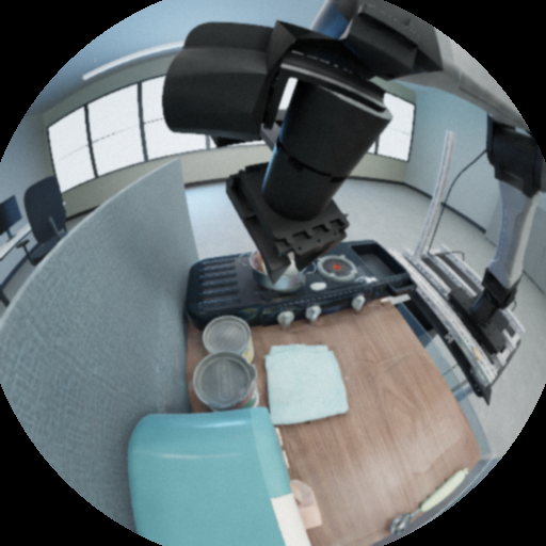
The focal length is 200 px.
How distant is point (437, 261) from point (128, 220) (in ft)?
2.512

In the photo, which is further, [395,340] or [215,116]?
[395,340]

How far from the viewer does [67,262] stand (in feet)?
0.259

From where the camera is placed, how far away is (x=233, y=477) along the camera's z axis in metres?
0.066

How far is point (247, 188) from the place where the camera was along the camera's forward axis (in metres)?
0.159

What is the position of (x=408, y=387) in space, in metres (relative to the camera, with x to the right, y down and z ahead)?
(0.211, 0.178, 0.230)

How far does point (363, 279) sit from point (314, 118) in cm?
33.1

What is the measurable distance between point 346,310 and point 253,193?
0.953 ft

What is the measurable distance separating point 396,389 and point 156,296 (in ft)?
1.197

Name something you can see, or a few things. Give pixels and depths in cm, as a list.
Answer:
- mint green cloth (317,375): 25.6 cm
- metal pot (290,279): 31.0 cm

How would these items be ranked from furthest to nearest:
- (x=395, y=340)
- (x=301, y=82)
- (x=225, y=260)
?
(x=225, y=260) > (x=395, y=340) > (x=301, y=82)

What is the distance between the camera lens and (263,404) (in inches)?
9.13

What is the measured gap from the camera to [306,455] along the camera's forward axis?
0.571ft

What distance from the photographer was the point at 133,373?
134 mm

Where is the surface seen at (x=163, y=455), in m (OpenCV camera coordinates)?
(-0.063, 0.105, 0.070)

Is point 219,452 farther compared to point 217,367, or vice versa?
point 217,367

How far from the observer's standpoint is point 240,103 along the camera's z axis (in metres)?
0.070

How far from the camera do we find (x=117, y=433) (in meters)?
0.080
